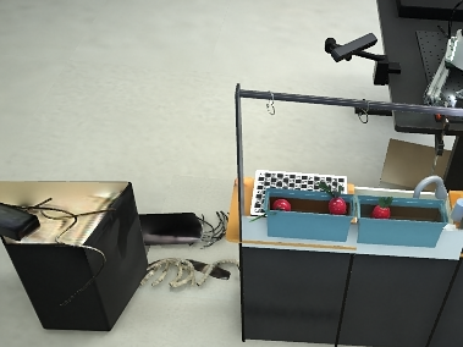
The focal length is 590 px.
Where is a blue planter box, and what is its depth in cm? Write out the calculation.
Pixel: (412, 222)
Edge pixels: (356, 219), (446, 224)
Size in the image = √((446 - 356)² + (224 - 219)²) = 90 px
Actual size ≈ 25.5 cm
Depth = focal length · actual size / size in the image = 590 · 25.5 / 90 = 167.2 cm
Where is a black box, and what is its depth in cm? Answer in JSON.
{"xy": [88, 259], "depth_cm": 189.5}
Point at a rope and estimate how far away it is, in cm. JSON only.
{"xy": [192, 279], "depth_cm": 237.0}
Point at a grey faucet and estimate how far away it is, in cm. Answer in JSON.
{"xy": [440, 189], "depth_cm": 176.0}
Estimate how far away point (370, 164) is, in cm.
295.8
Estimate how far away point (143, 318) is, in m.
2.24
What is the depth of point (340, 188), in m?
1.66
